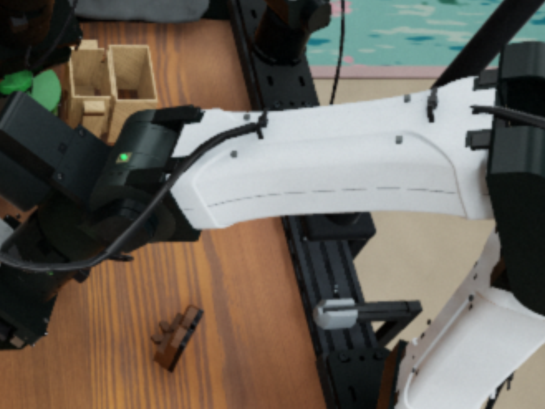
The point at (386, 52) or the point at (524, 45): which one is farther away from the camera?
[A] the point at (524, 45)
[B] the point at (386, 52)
[B]
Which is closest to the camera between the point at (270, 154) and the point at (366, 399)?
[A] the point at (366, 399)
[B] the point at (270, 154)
[B]
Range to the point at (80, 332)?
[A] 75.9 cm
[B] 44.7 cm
[A]
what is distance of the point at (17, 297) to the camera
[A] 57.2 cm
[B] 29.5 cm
[A]
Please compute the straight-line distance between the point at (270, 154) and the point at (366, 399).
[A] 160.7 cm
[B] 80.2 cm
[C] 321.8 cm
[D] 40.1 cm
[D]
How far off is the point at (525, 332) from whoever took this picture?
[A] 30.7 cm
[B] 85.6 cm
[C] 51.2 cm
[C]
